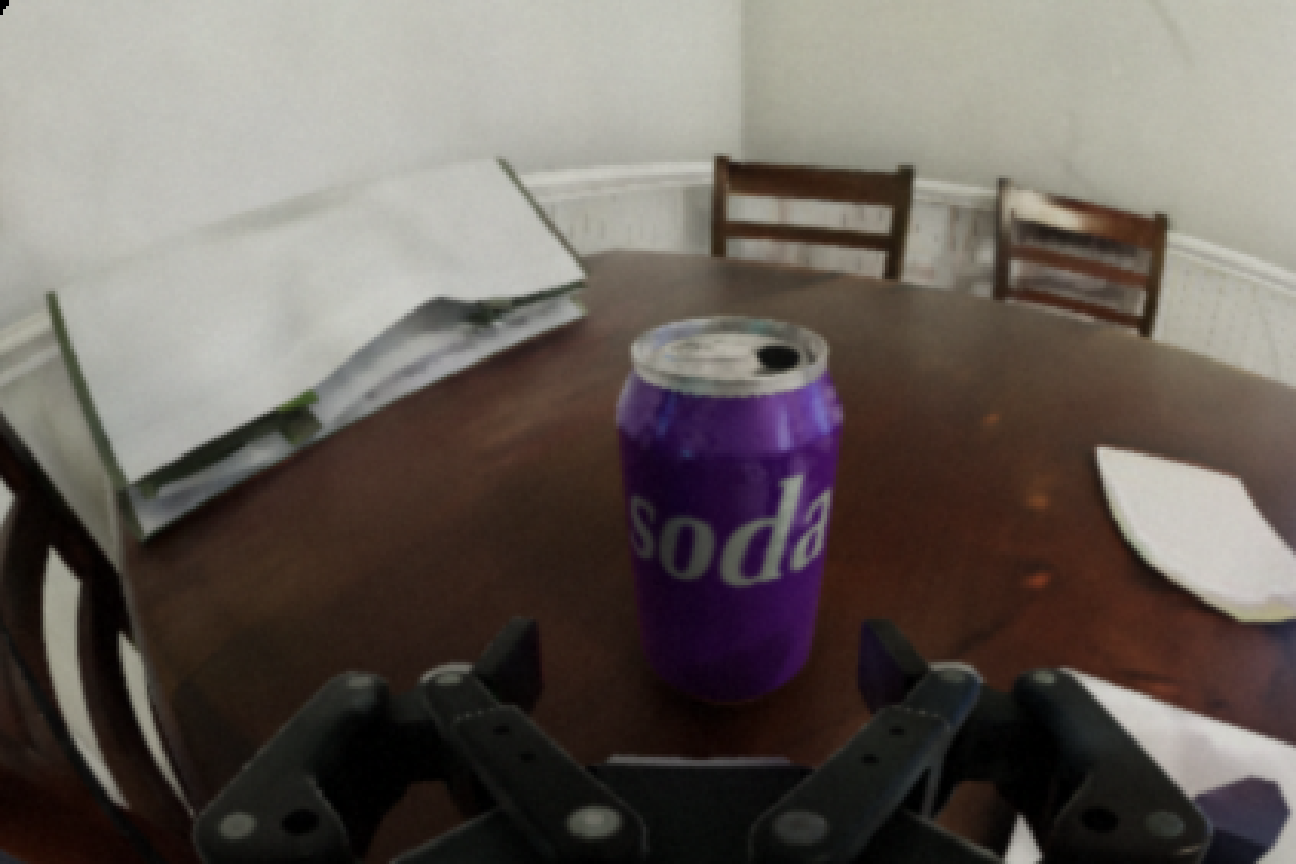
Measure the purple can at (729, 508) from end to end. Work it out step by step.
Actual span ≈ 12.9 cm
Edge pixels: (729, 315), (729, 704)
Span in the image = 704 - 315 = 389 px
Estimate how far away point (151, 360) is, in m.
0.283
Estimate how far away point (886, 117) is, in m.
1.229
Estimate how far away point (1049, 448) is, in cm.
36.7
